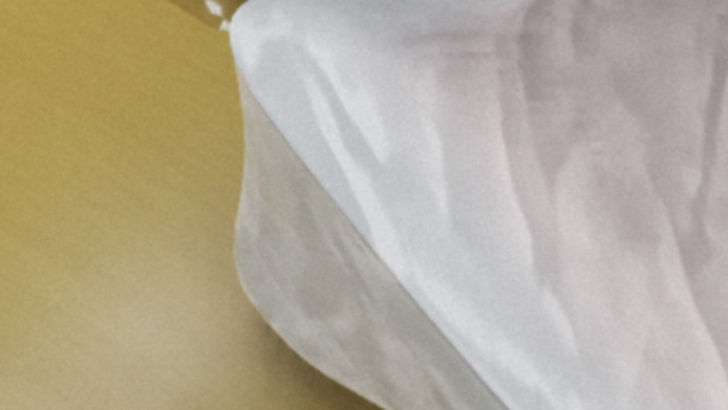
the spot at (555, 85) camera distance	12.0 in.
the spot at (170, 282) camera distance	12.6 in.
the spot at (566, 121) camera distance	12.0 in.
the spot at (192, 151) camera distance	13.5 in.
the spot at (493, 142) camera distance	10.8 in.
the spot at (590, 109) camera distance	12.3 in.
